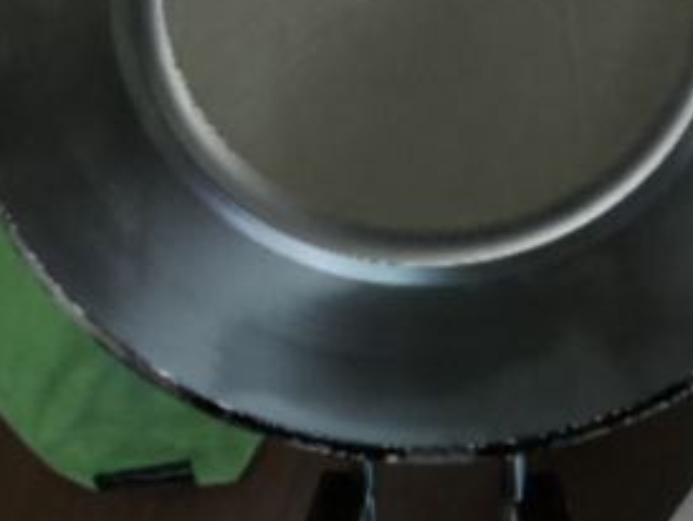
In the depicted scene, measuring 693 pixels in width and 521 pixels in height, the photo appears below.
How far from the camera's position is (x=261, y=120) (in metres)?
0.10

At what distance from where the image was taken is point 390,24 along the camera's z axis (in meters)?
0.09

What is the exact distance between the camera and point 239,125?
0.10 metres

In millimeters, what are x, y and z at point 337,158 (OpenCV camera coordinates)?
(-1, -15, 94)

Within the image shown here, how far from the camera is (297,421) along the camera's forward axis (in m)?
0.08

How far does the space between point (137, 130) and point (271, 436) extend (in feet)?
0.16

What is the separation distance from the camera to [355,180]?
9.4 cm

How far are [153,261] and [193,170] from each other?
1.7cm

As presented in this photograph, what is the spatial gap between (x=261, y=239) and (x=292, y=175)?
10 mm

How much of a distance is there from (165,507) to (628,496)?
0.20 meters

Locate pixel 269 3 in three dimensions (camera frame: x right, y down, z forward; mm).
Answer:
(-12, -39, 92)

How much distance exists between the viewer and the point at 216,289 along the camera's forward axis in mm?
89

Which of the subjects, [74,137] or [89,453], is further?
[89,453]

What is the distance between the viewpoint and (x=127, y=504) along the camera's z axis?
271mm

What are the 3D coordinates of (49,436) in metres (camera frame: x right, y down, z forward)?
(-0.137, 0.077, 0.264)

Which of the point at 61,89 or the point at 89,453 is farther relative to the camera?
the point at 89,453

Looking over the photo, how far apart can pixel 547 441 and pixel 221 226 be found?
2.17 inches

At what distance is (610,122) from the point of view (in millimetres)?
88

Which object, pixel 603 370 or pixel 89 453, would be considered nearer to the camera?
pixel 603 370

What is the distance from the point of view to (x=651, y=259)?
0.08 m

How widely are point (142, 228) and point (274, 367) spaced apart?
0.091ft
